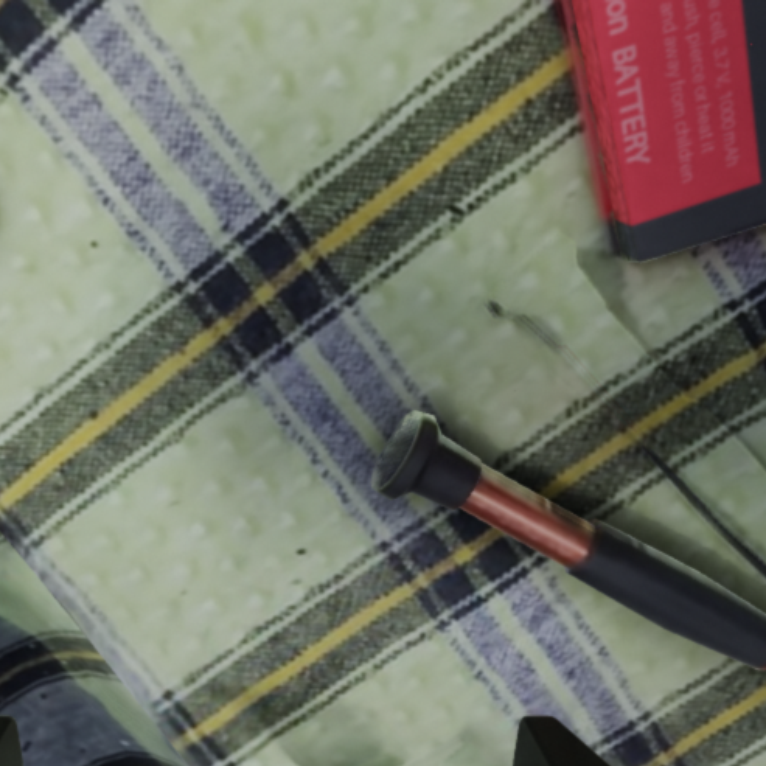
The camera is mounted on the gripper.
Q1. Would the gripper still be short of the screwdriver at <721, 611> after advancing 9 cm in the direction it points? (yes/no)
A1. no

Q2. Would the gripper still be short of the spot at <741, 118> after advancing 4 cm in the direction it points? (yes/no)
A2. yes

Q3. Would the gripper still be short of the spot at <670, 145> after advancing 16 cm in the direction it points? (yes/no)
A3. no

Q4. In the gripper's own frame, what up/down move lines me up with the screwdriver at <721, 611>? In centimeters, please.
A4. 1.5 cm down

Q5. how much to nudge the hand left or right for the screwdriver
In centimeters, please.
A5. 9.1 cm right

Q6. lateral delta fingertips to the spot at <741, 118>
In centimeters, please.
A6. 8.2 cm right

